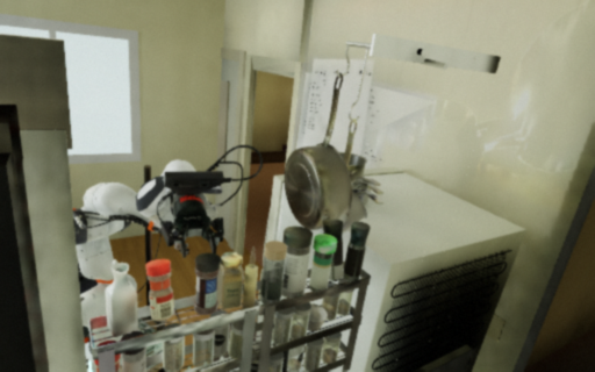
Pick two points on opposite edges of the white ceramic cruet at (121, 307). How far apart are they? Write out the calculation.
Real size ≈ 13.3 cm
Endpoints: (118, 262), (123, 334)
Size in pixels = sqrt((123 - 118)^2 + (334 - 262)^2) = 72 px
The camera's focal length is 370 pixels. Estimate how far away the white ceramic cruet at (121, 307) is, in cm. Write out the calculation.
Distance from the camera = focal length * real size / size in pixels = 370 * 13.3 / 72 = 68.3 cm
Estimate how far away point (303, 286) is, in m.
0.85
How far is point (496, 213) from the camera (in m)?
1.60
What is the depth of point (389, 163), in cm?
211.6
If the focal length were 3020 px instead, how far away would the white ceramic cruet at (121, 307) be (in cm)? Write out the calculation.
Distance from the camera = focal length * real size / size in pixels = 3020 * 13.3 / 72 = 557.9 cm
